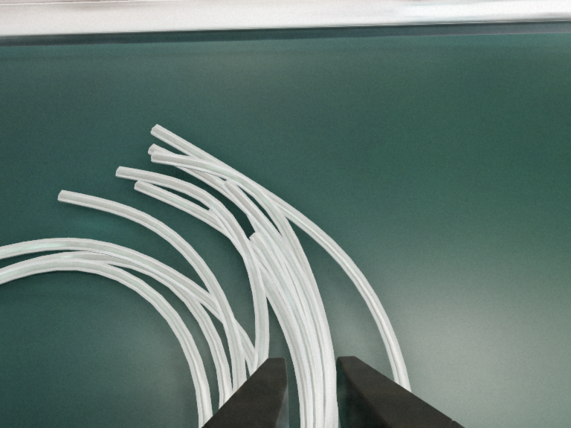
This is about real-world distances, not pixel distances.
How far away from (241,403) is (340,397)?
0.028 meters

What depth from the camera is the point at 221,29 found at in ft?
0.750

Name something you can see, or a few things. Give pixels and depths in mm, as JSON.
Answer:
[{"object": "long white strand", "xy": [242, 237], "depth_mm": 184}]

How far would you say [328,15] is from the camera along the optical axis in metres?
0.232

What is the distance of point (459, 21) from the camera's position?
231 millimetres

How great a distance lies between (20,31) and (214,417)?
22.8cm

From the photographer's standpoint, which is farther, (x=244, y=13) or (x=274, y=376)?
(x=244, y=13)

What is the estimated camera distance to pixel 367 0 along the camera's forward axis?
235 millimetres

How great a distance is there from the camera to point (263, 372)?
0.305 feet

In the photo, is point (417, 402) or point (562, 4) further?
point (562, 4)

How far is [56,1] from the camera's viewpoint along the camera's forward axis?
23.8cm

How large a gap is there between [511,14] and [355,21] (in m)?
0.075

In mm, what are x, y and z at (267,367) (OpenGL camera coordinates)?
(-4, -31, -96)

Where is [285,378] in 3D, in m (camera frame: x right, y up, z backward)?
(0.000, -0.031, -0.090)

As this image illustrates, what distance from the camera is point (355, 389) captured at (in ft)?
0.277

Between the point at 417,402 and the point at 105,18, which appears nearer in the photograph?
the point at 417,402

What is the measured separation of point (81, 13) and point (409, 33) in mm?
162

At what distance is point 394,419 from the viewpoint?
0.235 feet
